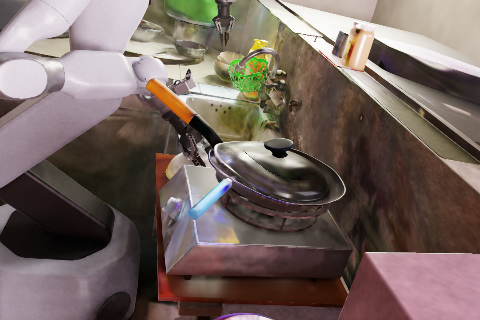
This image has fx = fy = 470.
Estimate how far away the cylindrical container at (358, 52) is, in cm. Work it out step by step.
Real size ~ 10.8 cm
Edge pixels: (351, 68), (363, 29)
Size in the image = sqrt((363 - 351)**2 + (68 - 29)**2) = 41 px
Depth = focal length * real size / size in the image = 470 * 10.8 / 41 = 123.8 cm
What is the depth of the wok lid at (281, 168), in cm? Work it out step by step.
Real size ~ 24.0 cm
Edge pixels: (234, 141), (327, 196)
Size in the image = sqrt((327 - 234)**2 + (196 - 141)**2) = 108 px
Depth = focal length * real size / size in the image = 470 * 24.0 / 108 = 104.4 cm
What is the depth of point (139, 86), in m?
1.153
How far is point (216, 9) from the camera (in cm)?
230.3
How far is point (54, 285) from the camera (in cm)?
136.3
